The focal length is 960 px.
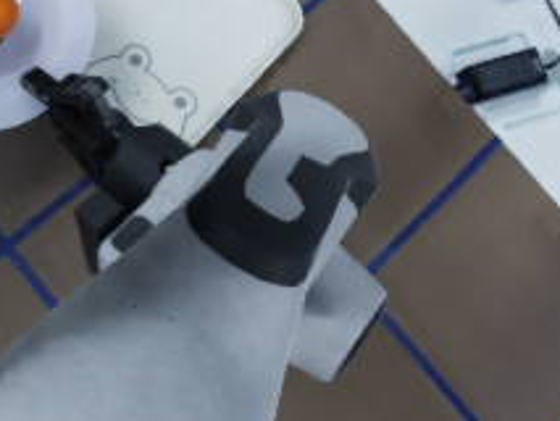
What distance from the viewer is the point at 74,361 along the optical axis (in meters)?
0.310

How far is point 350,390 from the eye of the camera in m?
0.928

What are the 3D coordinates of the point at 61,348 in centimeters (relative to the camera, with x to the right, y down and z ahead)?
(-7.2, 4.6, 31.9)

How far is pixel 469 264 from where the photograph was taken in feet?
3.306

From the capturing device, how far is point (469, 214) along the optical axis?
1023mm

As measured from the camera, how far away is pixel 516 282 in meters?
1.022

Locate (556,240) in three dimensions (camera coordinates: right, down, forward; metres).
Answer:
(0.282, 0.028, 1.052)

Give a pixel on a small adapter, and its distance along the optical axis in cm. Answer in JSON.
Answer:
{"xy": [527, 64], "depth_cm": 117.0}

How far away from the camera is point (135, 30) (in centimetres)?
93.2

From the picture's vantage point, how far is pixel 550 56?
122.0cm

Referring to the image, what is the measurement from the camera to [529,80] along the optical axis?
116.6 cm
